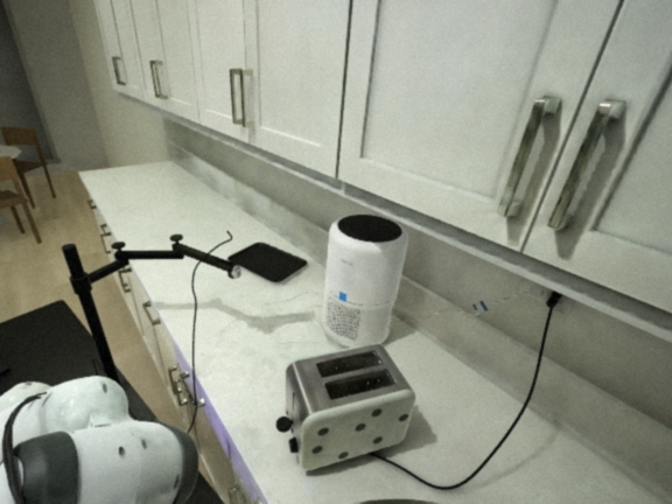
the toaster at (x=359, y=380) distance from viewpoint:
28.6 in.
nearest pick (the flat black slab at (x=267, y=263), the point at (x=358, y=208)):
The point at (x=358, y=208).
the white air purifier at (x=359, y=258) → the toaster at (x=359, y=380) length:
11.7 in.
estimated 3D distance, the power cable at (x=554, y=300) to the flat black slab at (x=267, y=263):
39.3 in.
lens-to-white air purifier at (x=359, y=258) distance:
34.4 in.
